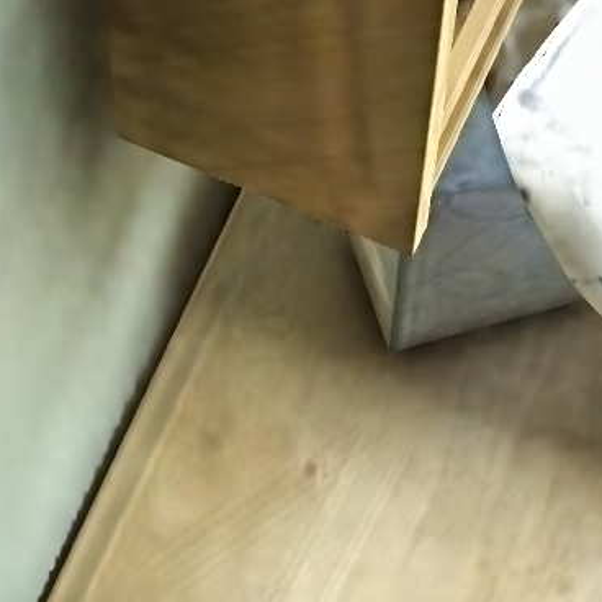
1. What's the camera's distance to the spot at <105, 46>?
approximately 75 cm
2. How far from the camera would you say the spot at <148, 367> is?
approximately 99 cm
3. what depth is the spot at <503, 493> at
approximately 96 cm
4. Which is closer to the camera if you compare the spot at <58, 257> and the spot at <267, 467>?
the spot at <58, 257>
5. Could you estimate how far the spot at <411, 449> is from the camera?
approximately 96 cm
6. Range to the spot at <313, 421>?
approximately 97 cm
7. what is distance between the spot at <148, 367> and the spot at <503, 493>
approximately 14 cm
